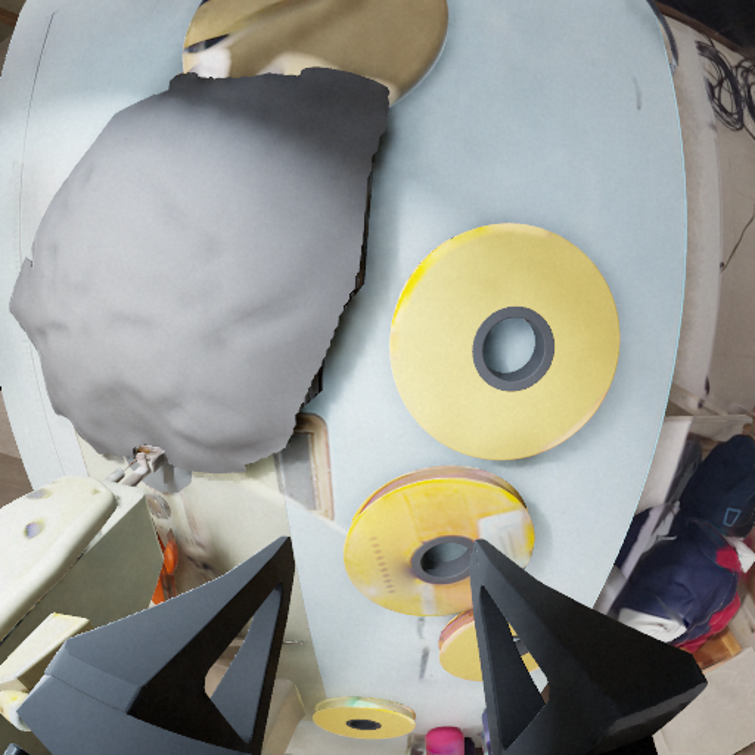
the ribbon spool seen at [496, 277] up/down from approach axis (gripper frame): 7.9cm up
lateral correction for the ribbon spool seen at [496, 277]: 5.1cm right
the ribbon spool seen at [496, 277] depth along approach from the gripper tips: 8.5cm
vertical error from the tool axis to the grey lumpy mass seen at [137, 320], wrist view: 6.2cm up
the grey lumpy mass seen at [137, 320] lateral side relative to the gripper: left
